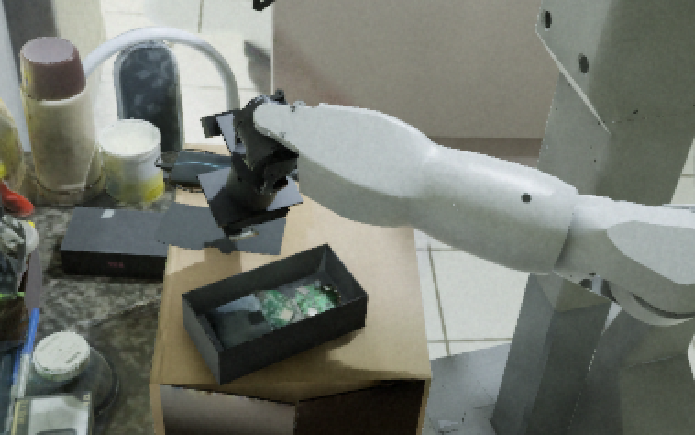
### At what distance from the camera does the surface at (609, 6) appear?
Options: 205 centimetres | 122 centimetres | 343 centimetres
122 centimetres

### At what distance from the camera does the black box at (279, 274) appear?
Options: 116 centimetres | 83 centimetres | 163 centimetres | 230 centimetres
116 centimetres

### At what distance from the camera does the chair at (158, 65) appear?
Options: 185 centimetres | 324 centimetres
185 centimetres

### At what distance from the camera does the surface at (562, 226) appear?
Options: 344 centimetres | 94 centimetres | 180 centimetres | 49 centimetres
94 centimetres

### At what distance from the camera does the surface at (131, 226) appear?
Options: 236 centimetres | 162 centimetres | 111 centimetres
162 centimetres

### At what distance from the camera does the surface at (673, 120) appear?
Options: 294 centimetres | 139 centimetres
139 centimetres

